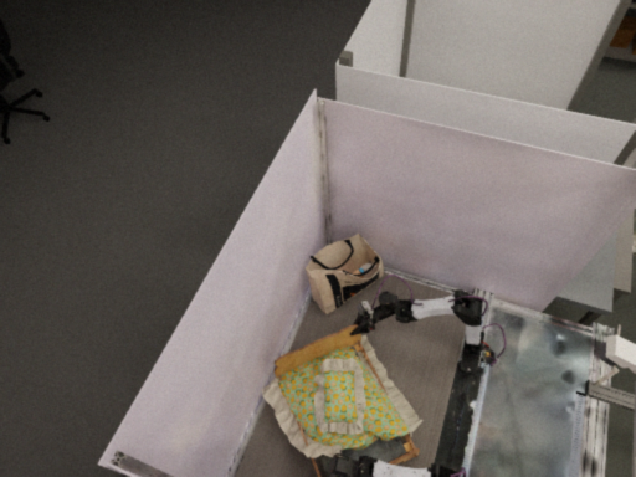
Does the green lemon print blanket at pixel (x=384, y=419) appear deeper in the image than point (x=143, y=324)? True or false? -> False.
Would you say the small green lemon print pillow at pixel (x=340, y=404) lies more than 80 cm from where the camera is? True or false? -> True.
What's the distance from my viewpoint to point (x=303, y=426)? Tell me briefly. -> 184 cm from the camera.
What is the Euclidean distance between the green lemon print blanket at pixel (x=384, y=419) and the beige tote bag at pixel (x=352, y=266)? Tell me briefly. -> Roughly 73 cm.
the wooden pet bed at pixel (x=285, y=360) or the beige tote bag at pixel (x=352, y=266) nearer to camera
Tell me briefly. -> The closer one is the wooden pet bed.
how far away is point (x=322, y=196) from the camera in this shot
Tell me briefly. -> I'd estimate 206 cm.
